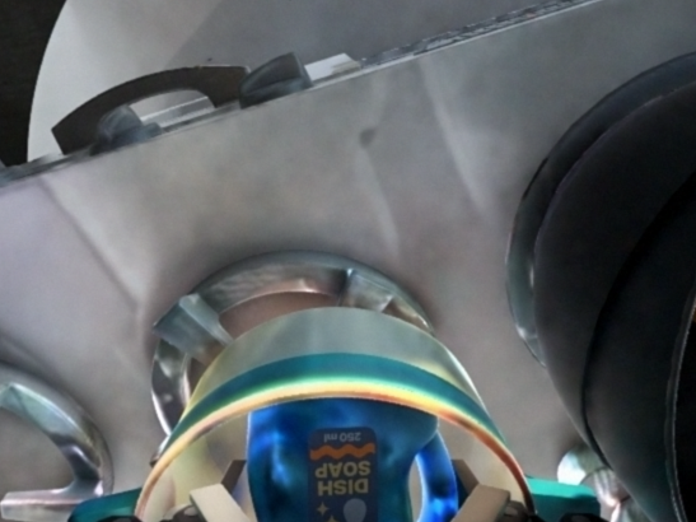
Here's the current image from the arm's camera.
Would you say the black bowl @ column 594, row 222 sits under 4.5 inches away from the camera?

No.

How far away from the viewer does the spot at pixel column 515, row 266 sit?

~8.6 inches.

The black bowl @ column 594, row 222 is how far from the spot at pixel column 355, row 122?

~3.6 inches.

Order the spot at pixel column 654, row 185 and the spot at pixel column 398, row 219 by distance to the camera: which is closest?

The spot at pixel column 654, row 185.

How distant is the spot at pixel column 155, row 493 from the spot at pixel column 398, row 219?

~5.2 inches.

